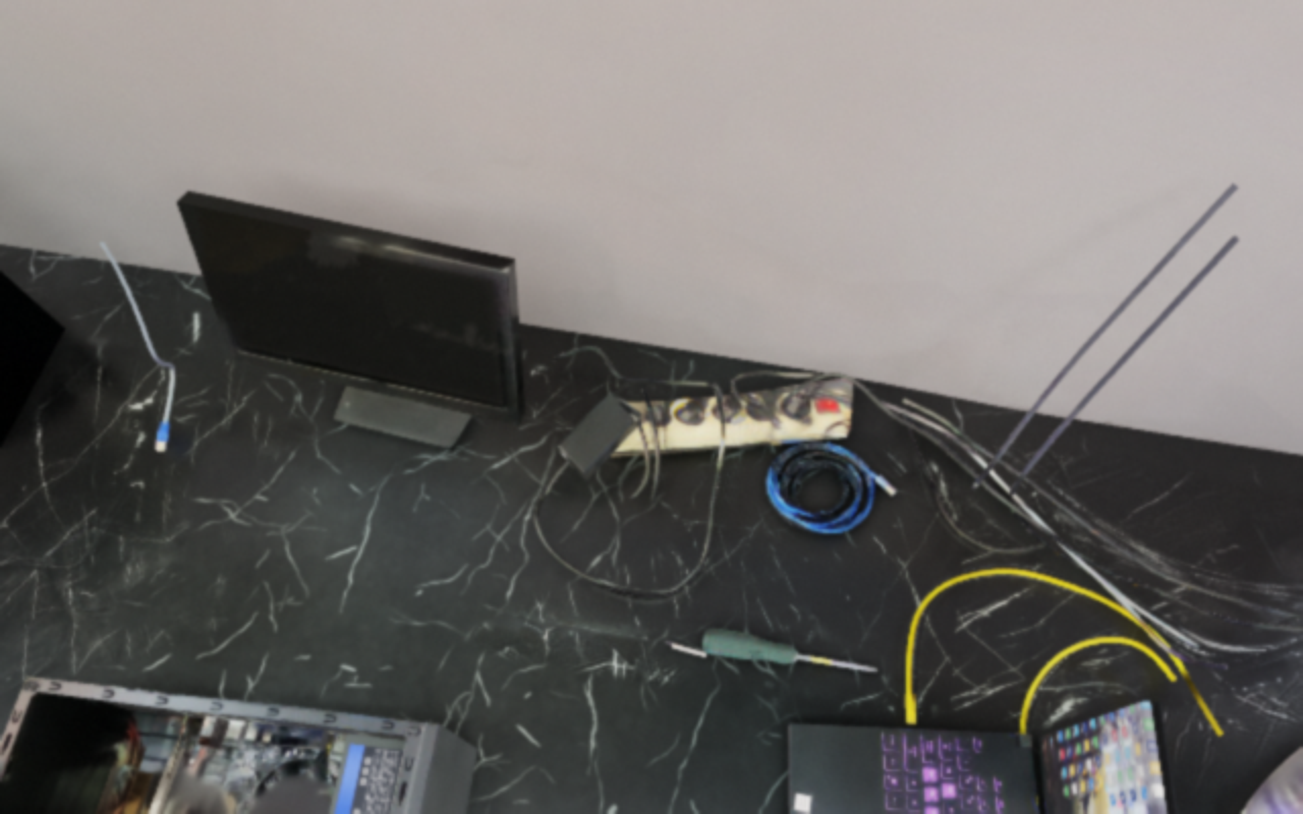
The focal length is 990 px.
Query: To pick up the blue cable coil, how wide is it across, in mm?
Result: 124 mm
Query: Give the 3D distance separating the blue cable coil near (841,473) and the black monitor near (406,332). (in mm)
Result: 542 mm
